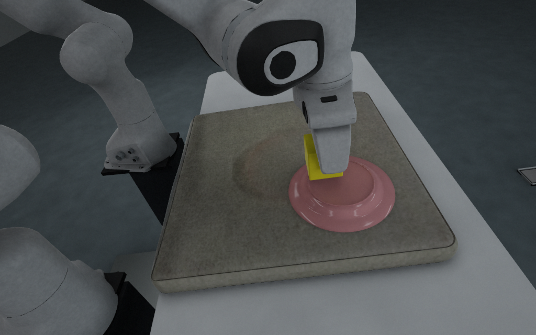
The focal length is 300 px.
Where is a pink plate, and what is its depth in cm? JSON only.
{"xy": [346, 193], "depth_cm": 53.9}
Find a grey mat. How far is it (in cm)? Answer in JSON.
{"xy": [220, 214], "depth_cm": 57.4}
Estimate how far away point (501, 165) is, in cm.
156.3
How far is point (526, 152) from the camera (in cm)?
160.9
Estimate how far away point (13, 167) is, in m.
0.38
